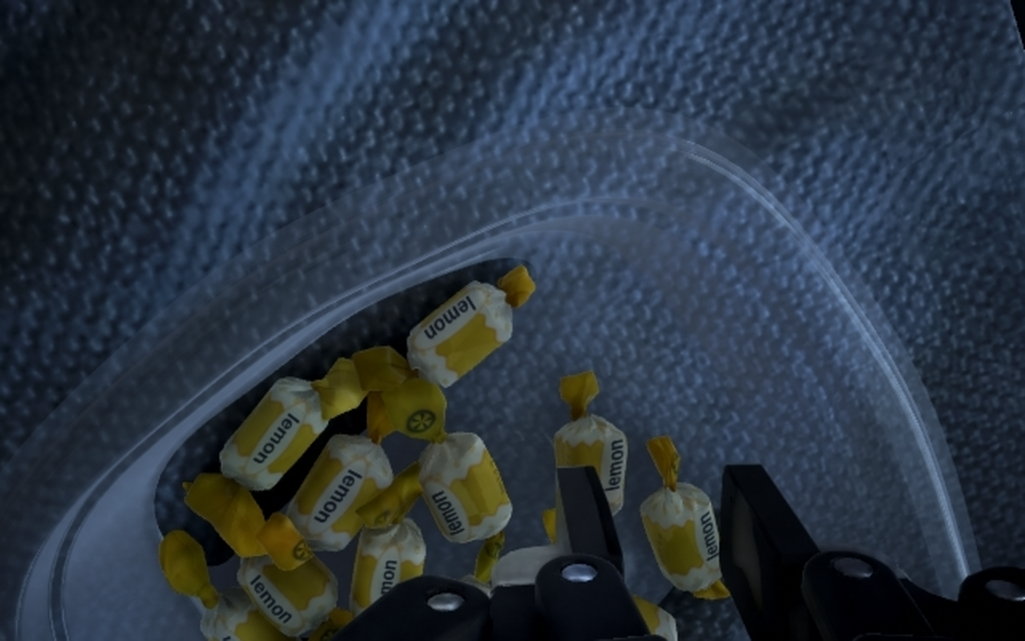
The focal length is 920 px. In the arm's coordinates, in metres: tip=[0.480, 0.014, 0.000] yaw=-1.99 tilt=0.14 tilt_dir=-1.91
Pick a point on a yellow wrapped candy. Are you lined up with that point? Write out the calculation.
Yellow wrapped candy: at (689, 550)
Where the gripper would land: (602, 443)
Offset right in the image: about 0.022 m
Offset up in the image: about -0.028 m
Image right, in the arm's axes = (cos(yaw), sin(yaw)) = (cos(-1.99), sin(-1.99)) = (-0.407, -0.913)
Image up, in the arm's axes = (-sin(yaw), cos(yaw)) = (0.913, -0.407)
Move = offset right * image right + offset up * image up = 0.022 * (-0.407, -0.913) + (-0.028) * (0.913, -0.407) = (-0.035, -0.009) m
Goal = tip + move = (0.480, 0.014) + (-0.035, -0.009) = (0.445, 0.005) m
Distance to move = sqrt((-0.035)^2 + (-0.009)^2) = 0.036 m
Lined up (within 0.02 m)? 0.036 >= 0.02, so no
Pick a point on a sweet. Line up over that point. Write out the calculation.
Sweet: at (266, 428)
Where the gripper would land: (602, 443)
Offset right in the image: about -0.073 m
Offset up in the image: about 0.006 m
Image right, in the arm's axes = (cos(yaw), sin(yaw)) = (cos(-1.99), sin(-1.99)) = (-0.407, -0.913)
Image up, in the arm's axes = (-sin(yaw), cos(yaw)) = (0.913, -0.407)
Move = offset right * image right + offset up * image up = -0.073 * (-0.407, -0.913) + 0.006 * (0.913, -0.407) = (0.035, 0.064) m
Goal = tip + move = (0.480, 0.014) + (0.035, 0.064) = (0.515, 0.078) m
Distance to move = sqrt(0.035^2 + 0.064^2) = 0.073 m
Lined up before moving (within 0.02 m)? 0.073 >= 0.02, so no
